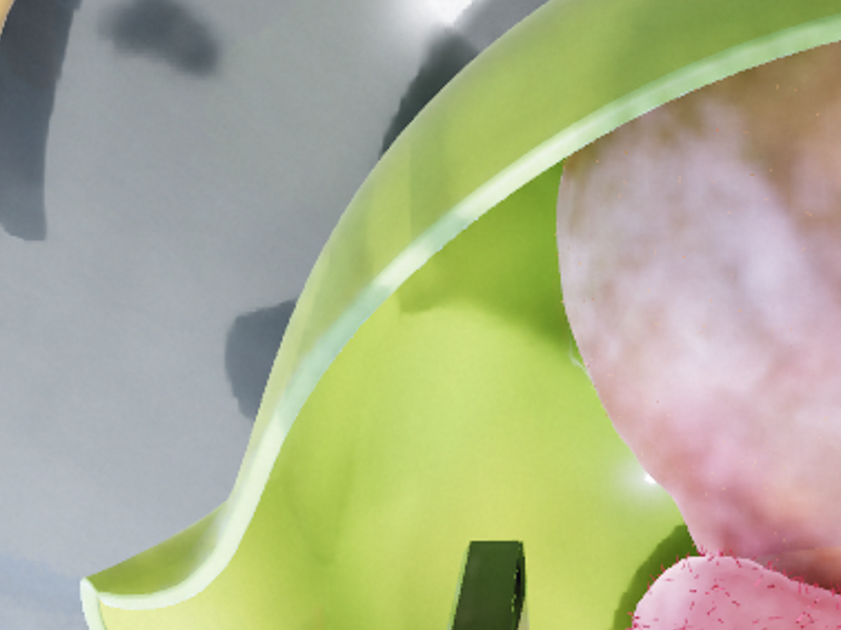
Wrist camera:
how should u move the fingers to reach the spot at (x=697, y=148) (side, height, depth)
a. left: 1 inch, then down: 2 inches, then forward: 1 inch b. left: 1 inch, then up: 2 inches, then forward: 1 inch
b
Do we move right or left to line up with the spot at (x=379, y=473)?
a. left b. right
a
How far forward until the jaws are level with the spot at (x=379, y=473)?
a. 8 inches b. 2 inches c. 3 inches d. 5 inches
c
